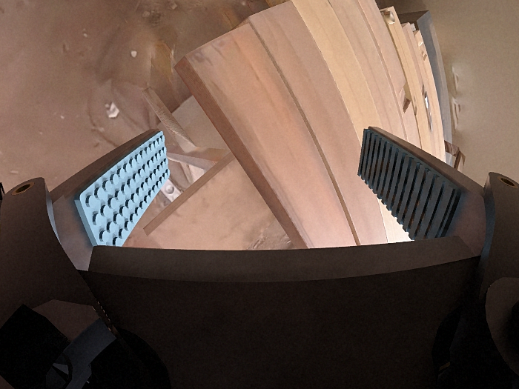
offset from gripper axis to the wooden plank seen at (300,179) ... Right 6 centimetres and down 11 centimetres.
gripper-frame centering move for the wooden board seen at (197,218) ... Left 8 centimetres and down 15 centimetres.
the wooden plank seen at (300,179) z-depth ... 35 centimetres.
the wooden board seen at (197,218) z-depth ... 32 centimetres.
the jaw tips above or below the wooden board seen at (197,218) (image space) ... Above.
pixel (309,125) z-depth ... 34 centimetres.
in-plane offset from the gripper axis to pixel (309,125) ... Right 8 centimetres and down 4 centimetres.
